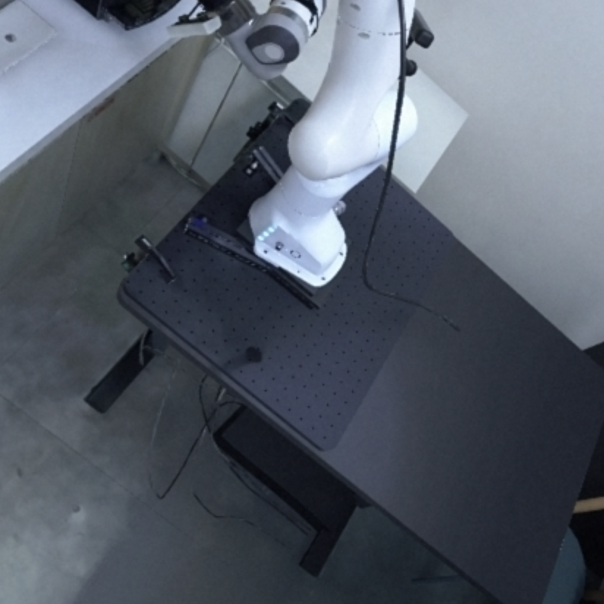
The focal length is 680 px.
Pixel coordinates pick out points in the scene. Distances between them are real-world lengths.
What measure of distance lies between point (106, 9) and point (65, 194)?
1.650 feet

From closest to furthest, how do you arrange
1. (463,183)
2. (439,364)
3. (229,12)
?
(229,12) < (439,364) < (463,183)

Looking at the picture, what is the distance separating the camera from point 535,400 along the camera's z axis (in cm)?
161.4

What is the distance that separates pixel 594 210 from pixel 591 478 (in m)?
0.884

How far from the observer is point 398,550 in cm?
232.0

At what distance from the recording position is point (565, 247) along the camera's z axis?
7.775 ft

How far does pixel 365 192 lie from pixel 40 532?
1.290 metres

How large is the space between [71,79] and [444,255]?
926mm

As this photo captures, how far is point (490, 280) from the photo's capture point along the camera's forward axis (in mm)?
1699

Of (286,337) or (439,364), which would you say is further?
(439,364)

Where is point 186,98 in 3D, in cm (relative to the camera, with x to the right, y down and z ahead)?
(-36.1, -64.1, 219.5)

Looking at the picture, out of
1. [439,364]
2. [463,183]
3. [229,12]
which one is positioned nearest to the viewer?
[229,12]

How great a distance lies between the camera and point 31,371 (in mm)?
2055

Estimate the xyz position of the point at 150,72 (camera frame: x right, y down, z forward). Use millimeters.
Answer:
(-371, -564, 1715)

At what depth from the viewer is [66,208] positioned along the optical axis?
1.935 metres

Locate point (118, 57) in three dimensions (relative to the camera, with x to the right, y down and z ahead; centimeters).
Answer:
(-40.8, -54.3, 155.7)

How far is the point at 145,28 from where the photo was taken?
1.620 m

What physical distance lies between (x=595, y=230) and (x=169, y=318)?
159.4 cm

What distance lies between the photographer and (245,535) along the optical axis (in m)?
2.127

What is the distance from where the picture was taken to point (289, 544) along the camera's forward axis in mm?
2174

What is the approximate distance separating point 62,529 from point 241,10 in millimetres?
1453

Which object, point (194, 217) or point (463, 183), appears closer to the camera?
point (194, 217)
